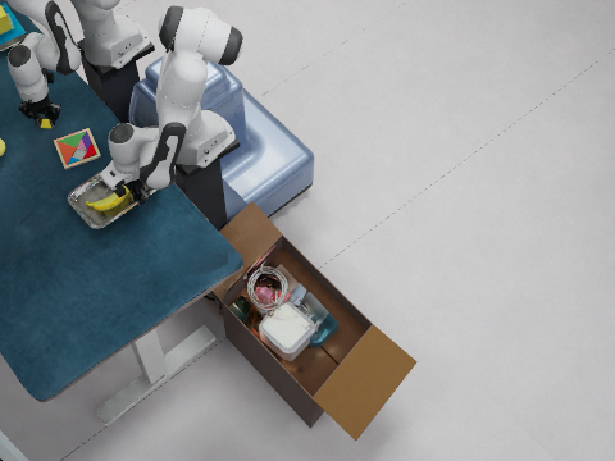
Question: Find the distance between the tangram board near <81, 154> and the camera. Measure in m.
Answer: 2.91m.

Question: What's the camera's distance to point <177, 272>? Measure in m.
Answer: 2.72m.

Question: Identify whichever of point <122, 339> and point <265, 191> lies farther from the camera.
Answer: Point <265, 191>.

